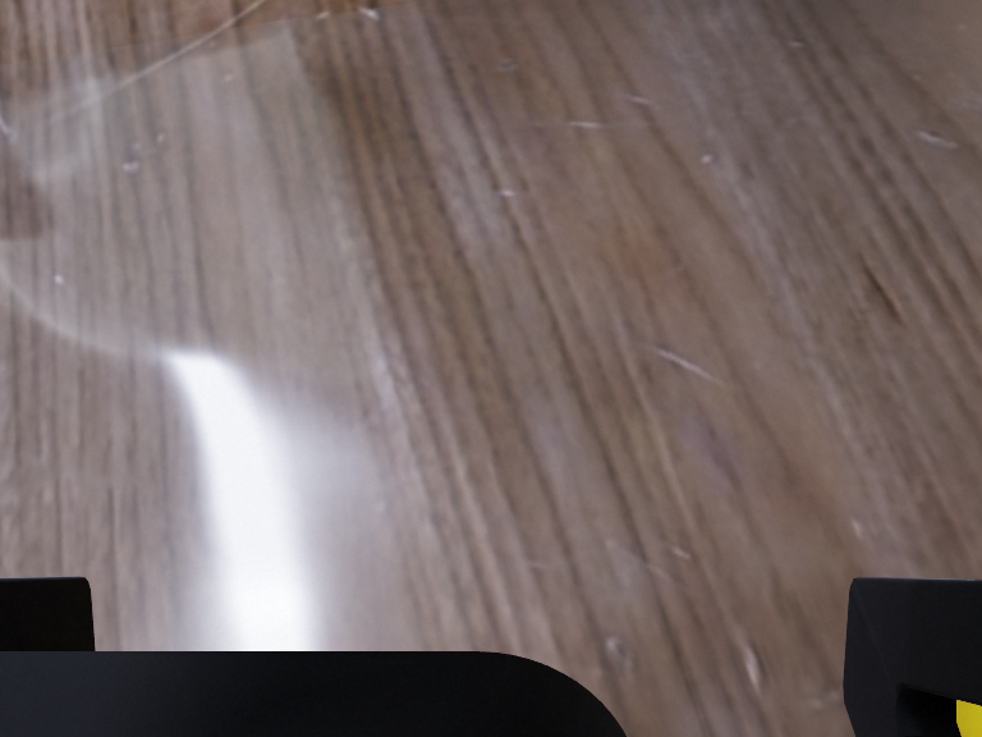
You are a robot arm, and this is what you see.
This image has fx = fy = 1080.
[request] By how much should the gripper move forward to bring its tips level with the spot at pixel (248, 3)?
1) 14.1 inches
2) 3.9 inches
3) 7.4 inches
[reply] 3)
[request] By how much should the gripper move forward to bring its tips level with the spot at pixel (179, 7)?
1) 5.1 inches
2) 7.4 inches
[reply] 2)
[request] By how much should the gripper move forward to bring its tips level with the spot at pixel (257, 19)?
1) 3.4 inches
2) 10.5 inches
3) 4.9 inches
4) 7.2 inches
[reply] 4)
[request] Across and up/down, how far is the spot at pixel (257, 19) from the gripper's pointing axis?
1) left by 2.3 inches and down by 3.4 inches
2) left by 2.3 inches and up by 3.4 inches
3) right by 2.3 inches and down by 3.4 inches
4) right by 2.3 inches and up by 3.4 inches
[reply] 2)
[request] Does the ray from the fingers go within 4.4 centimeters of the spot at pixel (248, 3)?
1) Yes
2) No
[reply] 2)
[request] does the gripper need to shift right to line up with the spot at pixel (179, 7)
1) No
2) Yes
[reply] 1)
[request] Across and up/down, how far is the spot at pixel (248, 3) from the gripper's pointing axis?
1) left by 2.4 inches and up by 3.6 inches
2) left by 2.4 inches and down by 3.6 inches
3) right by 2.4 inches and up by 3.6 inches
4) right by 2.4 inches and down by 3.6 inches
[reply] 1)
